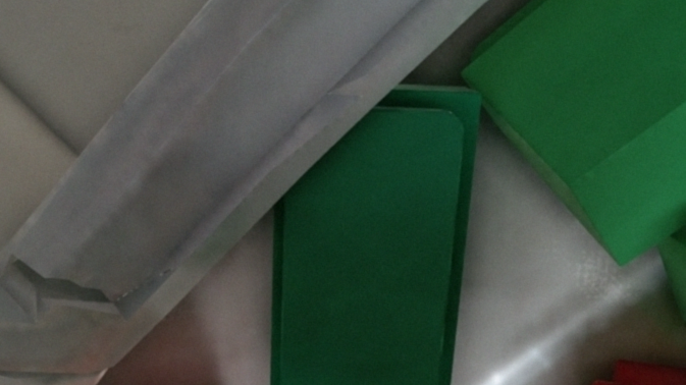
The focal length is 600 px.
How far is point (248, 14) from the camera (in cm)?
6.7
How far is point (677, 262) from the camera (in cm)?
10.2
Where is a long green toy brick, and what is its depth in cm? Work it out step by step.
Location: (402, 251)
Endpoints: (273, 253), (462, 273)
Size in pixels = √((462 − 273)² + (273 − 253)²) = 190 px
Actual size ≈ 3.2 cm
Depth = focal length × actual size ÷ size in pixels = 600 × 3.2 ÷ 190 = 10.1 cm
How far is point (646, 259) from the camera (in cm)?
11.1
